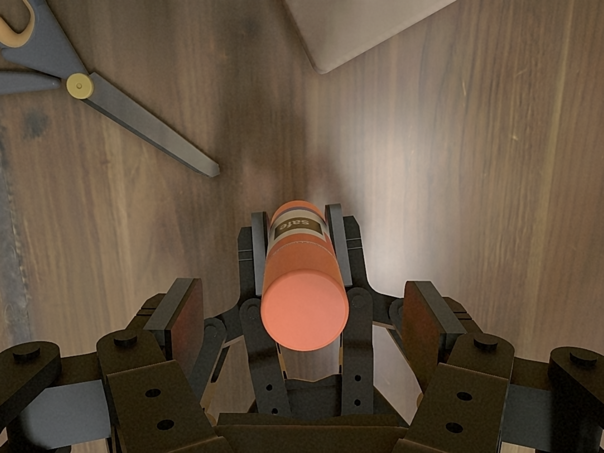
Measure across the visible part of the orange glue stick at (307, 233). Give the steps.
Physical size ~ 2.5 cm
Edge pixels: (269, 237), (328, 232)
Apparent size = sqrt((328 - 269)**2 + (237 - 232)**2) = 59 px
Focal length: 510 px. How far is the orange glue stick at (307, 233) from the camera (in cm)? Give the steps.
Distance = focal length * physical size / apparent size = 510 * 2.5 / 59 = 21.6 cm
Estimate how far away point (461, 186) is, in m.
0.336
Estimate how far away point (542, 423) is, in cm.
10.5
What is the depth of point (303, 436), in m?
0.082
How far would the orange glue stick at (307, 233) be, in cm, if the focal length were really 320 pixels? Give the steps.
Distance = focal length * physical size / apparent size = 320 * 2.5 / 59 = 13.6 cm
